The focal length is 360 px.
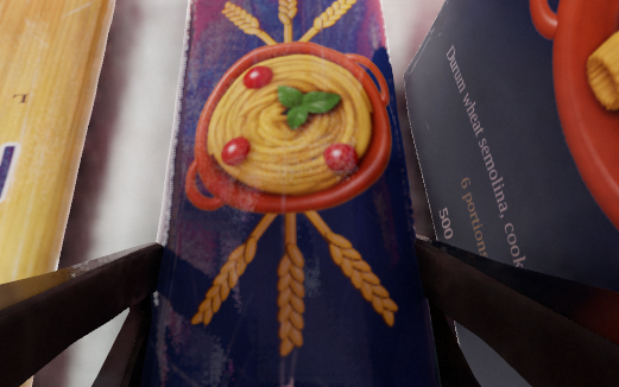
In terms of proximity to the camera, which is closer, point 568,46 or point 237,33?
point 568,46

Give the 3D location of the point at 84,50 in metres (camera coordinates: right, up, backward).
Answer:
(-0.074, 0.047, -0.115)

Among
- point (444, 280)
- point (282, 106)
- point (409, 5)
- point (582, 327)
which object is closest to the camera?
point (582, 327)

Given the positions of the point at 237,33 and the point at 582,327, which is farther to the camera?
the point at 237,33

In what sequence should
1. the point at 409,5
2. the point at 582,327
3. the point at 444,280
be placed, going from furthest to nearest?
the point at 409,5 > the point at 444,280 > the point at 582,327

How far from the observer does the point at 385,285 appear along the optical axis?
7.3cm

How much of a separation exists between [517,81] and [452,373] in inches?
2.67

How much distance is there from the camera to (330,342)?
0.068m

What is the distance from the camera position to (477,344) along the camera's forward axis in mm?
103

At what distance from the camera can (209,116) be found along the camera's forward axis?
0.307 feet

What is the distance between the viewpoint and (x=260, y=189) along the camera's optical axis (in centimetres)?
7.9

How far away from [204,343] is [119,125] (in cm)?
9.3

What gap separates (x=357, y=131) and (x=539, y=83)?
0.041 meters

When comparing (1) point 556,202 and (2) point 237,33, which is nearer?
(1) point 556,202

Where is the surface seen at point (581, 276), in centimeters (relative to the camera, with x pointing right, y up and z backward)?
(5.3, -1.6, -7.4)

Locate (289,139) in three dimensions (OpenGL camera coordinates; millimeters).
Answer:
(-5, 13, -84)

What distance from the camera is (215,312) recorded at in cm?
7.3

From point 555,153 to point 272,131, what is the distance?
0.061 m

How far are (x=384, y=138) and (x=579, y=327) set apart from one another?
0.057 metres

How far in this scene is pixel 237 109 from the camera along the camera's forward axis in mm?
90

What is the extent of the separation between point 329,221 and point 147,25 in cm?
12.8

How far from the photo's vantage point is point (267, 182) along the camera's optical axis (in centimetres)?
8.0

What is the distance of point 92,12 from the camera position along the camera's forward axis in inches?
4.75
